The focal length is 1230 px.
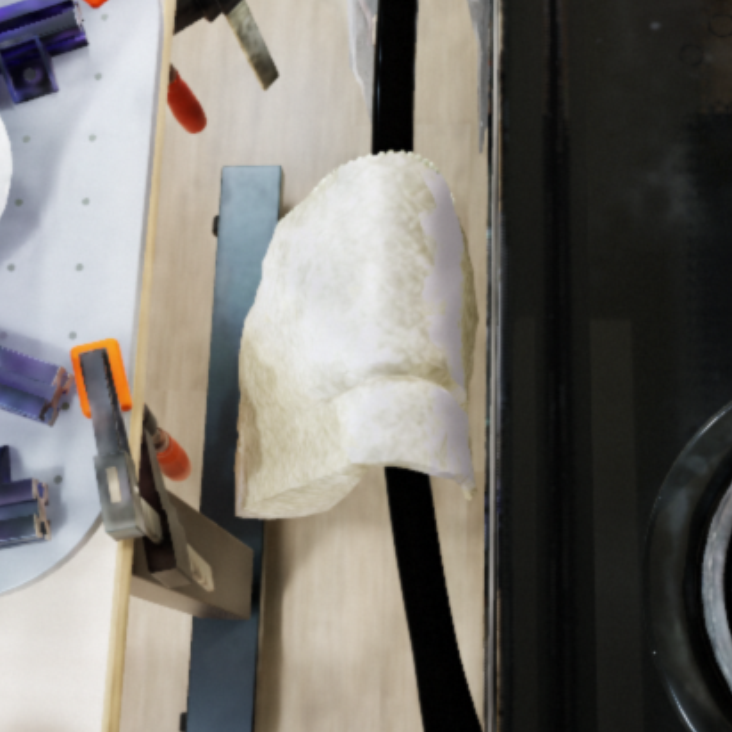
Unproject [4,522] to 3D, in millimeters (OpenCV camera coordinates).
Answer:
(-185, 80, 624)

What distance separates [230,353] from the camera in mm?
1417

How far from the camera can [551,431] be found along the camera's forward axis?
506 millimetres

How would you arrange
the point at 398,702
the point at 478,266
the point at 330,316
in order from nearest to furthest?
the point at 330,316 < the point at 398,702 < the point at 478,266

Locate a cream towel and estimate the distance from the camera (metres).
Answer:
(401, 369), 0.584 metres

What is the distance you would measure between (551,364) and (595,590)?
9.2 cm

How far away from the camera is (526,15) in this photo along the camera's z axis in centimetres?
55.5

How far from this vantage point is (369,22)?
0.71 meters

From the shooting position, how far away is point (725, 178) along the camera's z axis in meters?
0.54

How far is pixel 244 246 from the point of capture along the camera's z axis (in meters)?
1.45

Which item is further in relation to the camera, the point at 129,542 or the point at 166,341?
the point at 166,341

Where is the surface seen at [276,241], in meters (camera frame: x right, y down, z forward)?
(-0.049, -0.068, 0.671)

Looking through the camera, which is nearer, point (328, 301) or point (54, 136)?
point (328, 301)

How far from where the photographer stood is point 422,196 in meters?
0.61

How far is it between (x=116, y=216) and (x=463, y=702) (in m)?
0.33

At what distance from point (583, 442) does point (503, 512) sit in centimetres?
4.5

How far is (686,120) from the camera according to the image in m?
0.54

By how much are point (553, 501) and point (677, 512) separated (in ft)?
0.16
